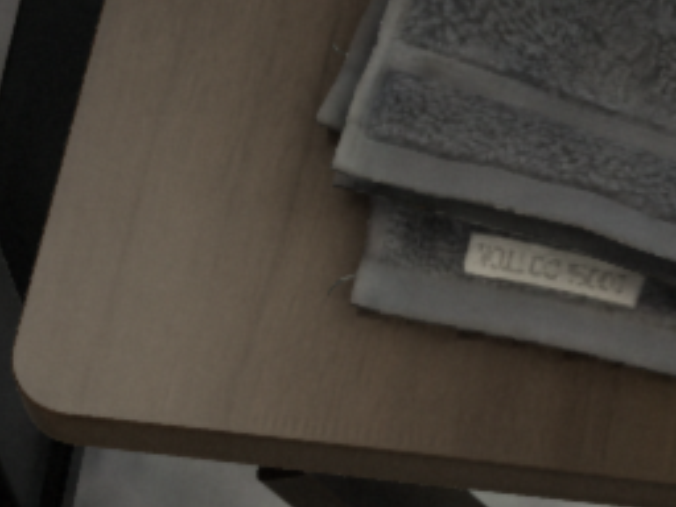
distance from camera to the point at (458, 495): 27.4 inches
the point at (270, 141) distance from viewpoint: 26.2 inches
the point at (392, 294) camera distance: 25.0 inches
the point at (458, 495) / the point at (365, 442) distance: 3.2 inches
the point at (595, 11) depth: 25.8 inches
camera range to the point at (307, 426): 24.6 inches
